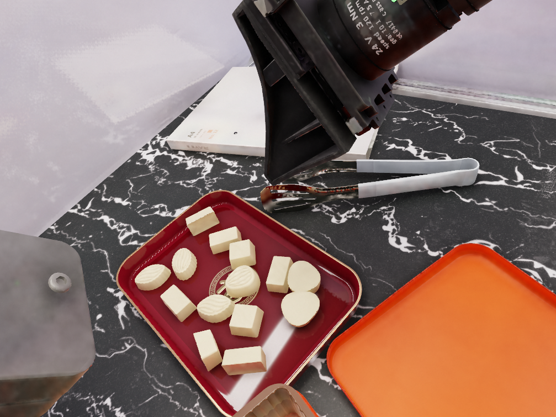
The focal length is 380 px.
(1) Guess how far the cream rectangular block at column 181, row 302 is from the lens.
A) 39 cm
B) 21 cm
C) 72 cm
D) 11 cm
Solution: A
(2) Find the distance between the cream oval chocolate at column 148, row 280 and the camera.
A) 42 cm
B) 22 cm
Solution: A
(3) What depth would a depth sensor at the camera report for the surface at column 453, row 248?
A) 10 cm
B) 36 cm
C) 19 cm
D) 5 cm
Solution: B
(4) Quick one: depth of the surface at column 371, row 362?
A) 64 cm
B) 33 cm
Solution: B
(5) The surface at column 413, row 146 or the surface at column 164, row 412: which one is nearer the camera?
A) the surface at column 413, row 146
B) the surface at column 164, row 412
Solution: B
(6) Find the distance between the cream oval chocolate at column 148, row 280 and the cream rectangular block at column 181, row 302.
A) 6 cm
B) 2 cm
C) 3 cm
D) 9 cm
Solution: A
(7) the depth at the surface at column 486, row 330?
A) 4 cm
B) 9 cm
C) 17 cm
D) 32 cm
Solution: D
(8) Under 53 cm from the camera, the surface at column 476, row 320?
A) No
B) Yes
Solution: B
